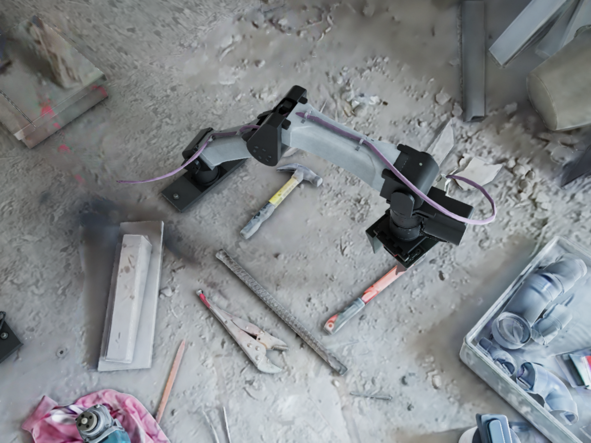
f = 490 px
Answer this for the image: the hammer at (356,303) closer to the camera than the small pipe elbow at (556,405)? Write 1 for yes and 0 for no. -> 0
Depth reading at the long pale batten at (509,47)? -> 126 cm.
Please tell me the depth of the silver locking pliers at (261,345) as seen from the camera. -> 96 cm.
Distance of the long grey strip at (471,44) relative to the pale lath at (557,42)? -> 21 cm.
